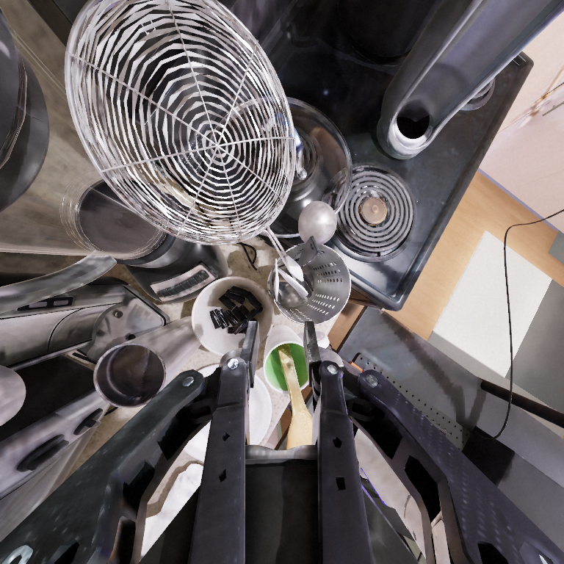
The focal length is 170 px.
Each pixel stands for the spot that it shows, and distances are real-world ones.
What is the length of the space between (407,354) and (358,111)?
26.39 inches

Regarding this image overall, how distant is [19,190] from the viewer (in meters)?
0.090

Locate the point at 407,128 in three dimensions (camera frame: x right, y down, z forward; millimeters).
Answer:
(300, -367, 410)

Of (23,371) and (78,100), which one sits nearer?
(78,100)

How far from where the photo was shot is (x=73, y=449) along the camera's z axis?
0.309 meters

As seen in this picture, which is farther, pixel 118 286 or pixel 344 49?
pixel 344 49

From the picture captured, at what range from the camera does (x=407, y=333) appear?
53.1cm

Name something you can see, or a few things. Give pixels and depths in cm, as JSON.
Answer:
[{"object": "steel tumbler", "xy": [133, 385], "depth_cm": 23.8}, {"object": "wire mesh strainer", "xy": [72, 76], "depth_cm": 9.6}, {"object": "white bowl", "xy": [225, 341], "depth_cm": 36.6}, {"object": "tall dark grey container", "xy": [507, 27], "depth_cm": 25.5}]

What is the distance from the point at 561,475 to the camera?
0.585 metres

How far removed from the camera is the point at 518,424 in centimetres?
57.0

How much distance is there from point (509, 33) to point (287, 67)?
0.370 meters

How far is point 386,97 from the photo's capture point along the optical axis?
391 millimetres

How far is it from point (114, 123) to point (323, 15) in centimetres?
63.6

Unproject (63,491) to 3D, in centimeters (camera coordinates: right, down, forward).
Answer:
(-6.0, 5.8, 4.7)

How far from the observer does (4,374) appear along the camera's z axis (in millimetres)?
170

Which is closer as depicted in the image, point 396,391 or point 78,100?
point 396,391

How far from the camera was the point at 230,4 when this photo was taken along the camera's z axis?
272 mm

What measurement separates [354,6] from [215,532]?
0.709m
